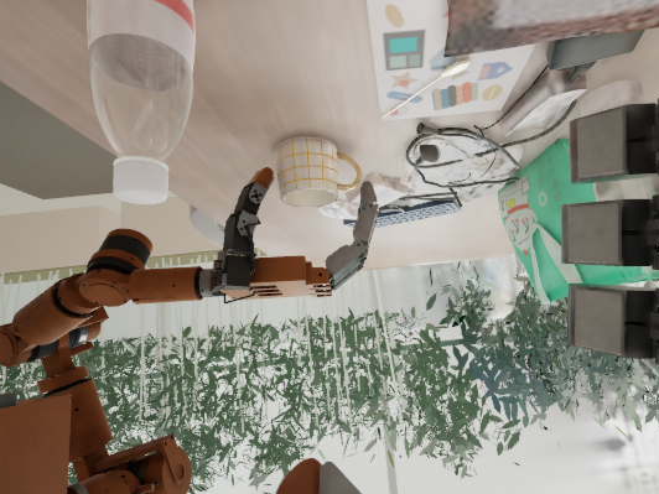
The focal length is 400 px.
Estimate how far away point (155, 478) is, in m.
0.705
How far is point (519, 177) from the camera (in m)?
0.765
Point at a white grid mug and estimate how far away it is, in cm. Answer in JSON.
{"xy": [311, 156], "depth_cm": 53.7}
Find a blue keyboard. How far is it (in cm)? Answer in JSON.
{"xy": [388, 219], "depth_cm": 95.6}
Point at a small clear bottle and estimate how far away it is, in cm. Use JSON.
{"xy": [140, 72], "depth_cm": 23.3}
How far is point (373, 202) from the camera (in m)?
0.594
